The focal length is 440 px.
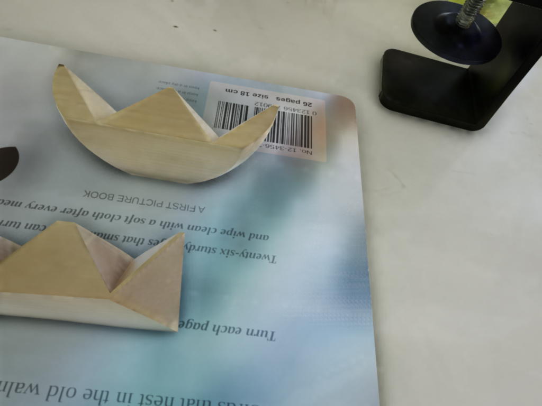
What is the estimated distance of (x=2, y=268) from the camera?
10.7 cm

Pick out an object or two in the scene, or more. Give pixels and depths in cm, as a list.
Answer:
- black clamp [413, 74]: 23.2 cm

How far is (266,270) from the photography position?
0.14 m

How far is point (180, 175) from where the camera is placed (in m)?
0.15

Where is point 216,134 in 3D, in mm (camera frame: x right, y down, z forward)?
(-21, -27, 172)

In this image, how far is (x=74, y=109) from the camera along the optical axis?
0.14 metres

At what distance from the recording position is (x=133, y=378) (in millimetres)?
117

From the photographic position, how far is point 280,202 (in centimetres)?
15.8

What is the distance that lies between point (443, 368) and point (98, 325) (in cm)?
11.3

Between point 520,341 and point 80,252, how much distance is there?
154mm

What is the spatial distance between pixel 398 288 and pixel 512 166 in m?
0.10

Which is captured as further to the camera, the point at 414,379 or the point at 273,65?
the point at 273,65

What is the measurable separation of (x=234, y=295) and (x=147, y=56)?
0.447 feet

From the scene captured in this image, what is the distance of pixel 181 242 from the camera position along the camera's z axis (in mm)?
120

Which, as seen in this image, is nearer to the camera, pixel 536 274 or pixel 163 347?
pixel 163 347

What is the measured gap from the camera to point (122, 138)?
0.454ft

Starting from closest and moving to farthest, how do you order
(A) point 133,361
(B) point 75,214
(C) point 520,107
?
(A) point 133,361 < (B) point 75,214 < (C) point 520,107

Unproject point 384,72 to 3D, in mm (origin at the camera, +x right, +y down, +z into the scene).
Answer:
(59, -69, 229)
